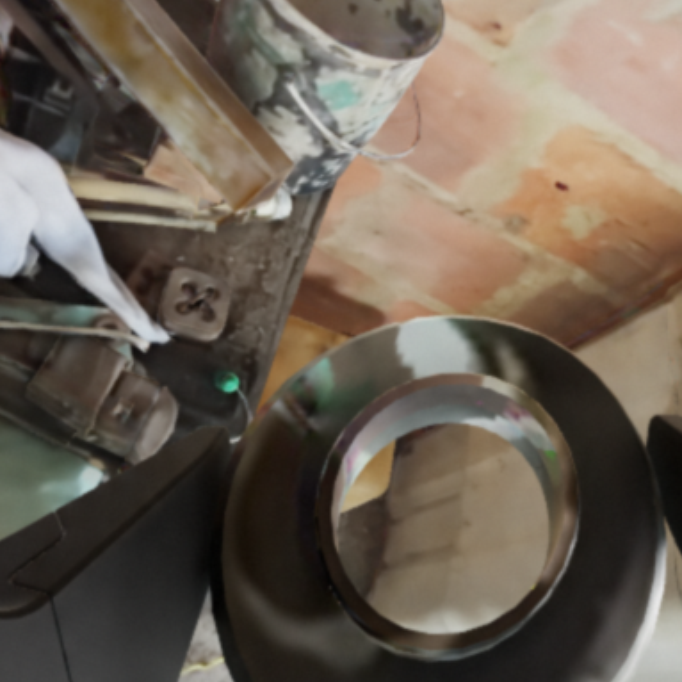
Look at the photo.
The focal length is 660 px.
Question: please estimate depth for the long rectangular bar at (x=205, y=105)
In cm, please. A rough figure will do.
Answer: It's roughly 41 cm from the lens.

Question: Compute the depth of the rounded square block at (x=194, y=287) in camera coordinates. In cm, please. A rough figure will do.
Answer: Close to 49 cm.

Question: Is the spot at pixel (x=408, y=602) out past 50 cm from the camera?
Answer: yes

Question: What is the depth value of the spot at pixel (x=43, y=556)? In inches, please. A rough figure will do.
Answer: Depth: 3 in.

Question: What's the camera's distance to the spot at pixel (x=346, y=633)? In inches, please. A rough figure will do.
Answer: Its depth is about 4 in.

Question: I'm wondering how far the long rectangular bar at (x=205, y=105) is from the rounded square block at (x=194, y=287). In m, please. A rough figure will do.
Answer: About 0.13 m, straight-line.

